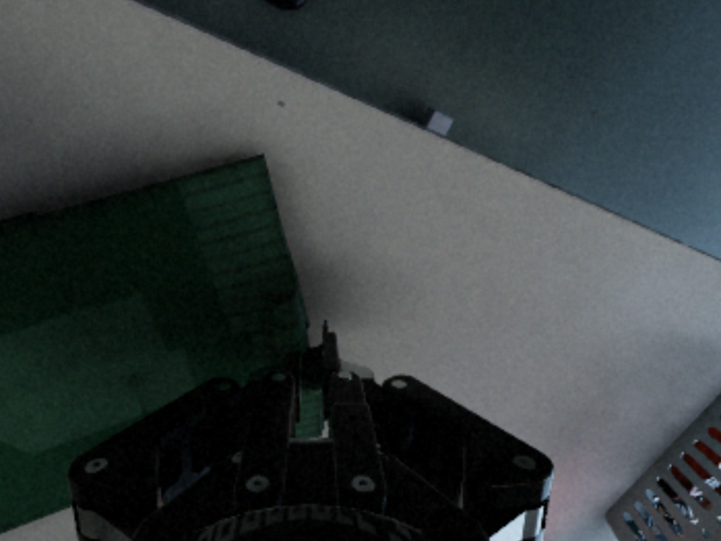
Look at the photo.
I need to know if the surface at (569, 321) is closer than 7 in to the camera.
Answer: no
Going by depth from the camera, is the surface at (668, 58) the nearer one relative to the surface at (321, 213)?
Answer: no
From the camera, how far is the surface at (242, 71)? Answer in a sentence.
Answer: Relative to the camera, the surface at (242, 71) sits at a depth of 6.4 in.
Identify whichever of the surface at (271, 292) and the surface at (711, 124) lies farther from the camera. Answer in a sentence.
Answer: Looking at the surface at (271, 292) and the surface at (711, 124), the one further back is the surface at (711, 124).
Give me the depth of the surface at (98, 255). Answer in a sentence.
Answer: The depth of the surface at (98, 255) is 6.5 in.
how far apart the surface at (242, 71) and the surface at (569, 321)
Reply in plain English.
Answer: Straight-line distance, the surface at (242, 71) to the surface at (569, 321): 10.2 in.
